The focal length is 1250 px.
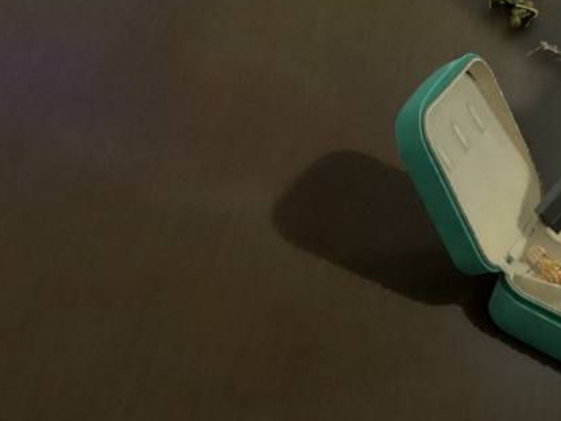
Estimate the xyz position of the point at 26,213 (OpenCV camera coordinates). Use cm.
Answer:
(-12.7, 0.2, 63.2)

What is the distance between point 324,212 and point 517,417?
159mm

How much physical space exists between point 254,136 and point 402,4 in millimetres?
211

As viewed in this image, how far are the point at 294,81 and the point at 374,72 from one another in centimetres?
6.0

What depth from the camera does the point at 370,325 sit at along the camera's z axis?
62.8 centimetres

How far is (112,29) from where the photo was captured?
0.772 meters

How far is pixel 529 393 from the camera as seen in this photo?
0.618 meters

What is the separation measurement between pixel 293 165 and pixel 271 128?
1.30 inches

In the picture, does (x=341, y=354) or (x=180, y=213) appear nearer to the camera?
(x=341, y=354)

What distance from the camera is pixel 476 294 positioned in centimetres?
66.5

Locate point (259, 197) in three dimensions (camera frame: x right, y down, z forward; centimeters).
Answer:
(-1.1, -0.7, 68.3)

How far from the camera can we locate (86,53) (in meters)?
0.746

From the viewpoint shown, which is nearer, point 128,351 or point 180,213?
point 128,351

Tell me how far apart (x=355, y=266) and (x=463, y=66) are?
0.120m

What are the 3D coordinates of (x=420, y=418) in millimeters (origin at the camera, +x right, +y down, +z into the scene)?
(66, 99, 588)

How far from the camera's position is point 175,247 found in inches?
25.13

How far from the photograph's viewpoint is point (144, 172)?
67.7 centimetres

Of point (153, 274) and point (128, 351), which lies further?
point (153, 274)

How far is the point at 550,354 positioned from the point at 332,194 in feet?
0.497

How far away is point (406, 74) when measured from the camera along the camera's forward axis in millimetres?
811

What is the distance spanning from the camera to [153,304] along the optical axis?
60.5 centimetres
